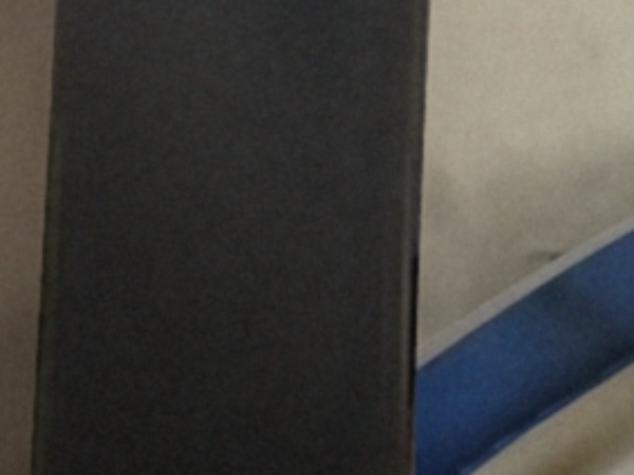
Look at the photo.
<question>Could you estimate how much farther the spot at pixel [572, 43] is from the camera than the spot at pixel [274, 245] (cm)? Answer in a sentence.</question>
<answer>The spot at pixel [572, 43] is 8.9 centimeters farther back.</answer>
<question>distance camera the spot at pixel [274, 126]
Give it in cm. Answer in a sentence.</question>
<answer>The spot at pixel [274, 126] sits about 9.4 centimeters away.</answer>
<question>Looking at this photo, would you say the spot at pixel [88, 113] is nearer to the camera than the spot at pixel [485, 413]? Write 1 for yes and 0 for no.</question>
<answer>1</answer>
<question>Which object has the greater depth, the spot at pixel [478, 86] or the spot at pixel [234, 10]? Tell me briefly.</question>
<answer>The spot at pixel [478, 86], I'd say.</answer>
<question>Taking depth into account, what's the distance between the spot at pixel [478, 86] and the spot at pixel [572, 43] (cm)? Tell me briefly.</question>
<answer>Best guess: 1.8 centimeters.</answer>
